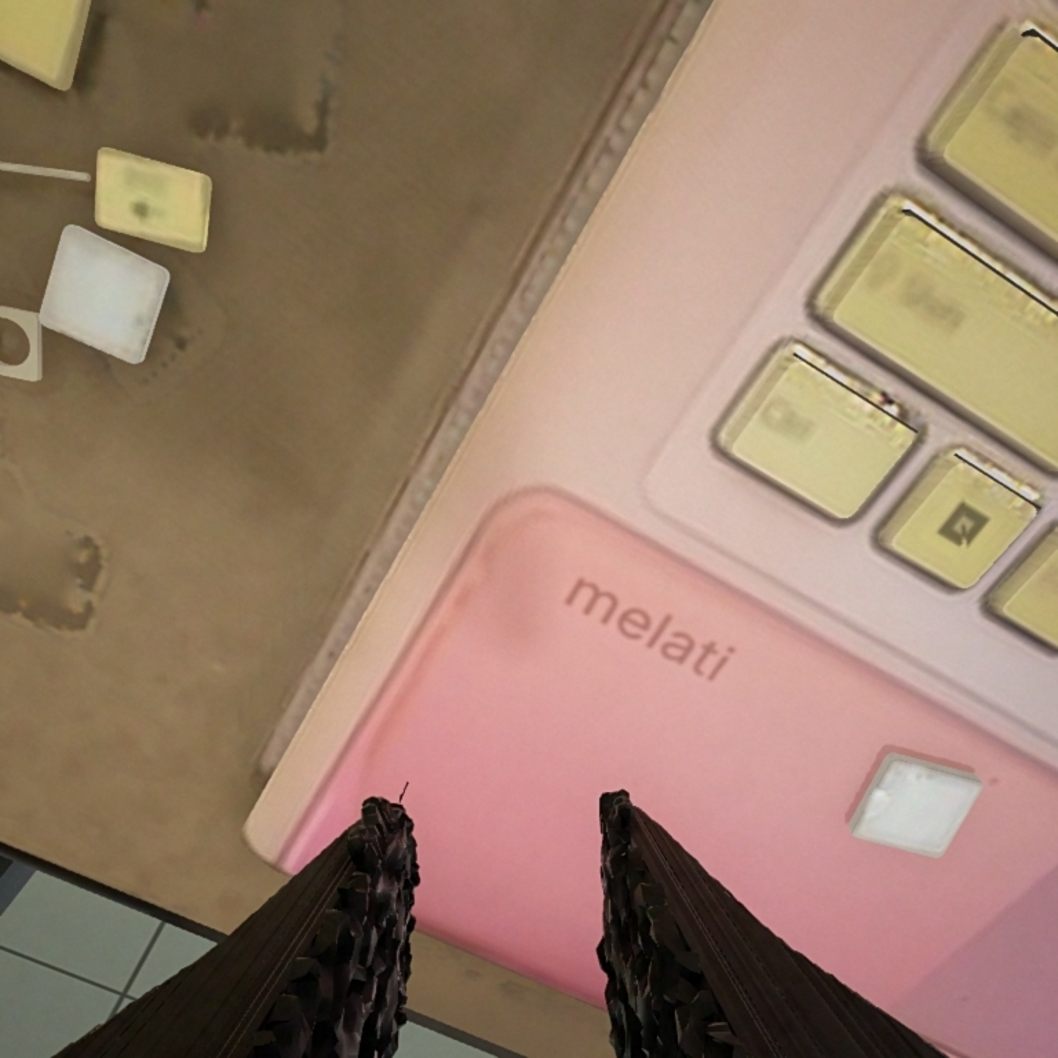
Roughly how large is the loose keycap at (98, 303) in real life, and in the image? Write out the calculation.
Actual size ≈ 1.5 cm
Edges: (82, 342), (123, 247)
Size in the image = √((123 - 82)² + (342 - 247)²) = 103 px
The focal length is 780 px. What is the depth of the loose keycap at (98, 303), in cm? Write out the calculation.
Distance from the camera = focal length · actual size / size in the image = 780 · 1.5 / 103 = 11.4 cm
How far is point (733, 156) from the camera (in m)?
0.087
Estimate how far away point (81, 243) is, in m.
0.105
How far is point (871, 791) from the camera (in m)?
0.118
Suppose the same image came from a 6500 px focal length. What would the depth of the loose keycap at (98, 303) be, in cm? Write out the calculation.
Distance from the camera = focal length · actual size / size in the image = 6500 · 1.5 / 103 = 94.7 cm
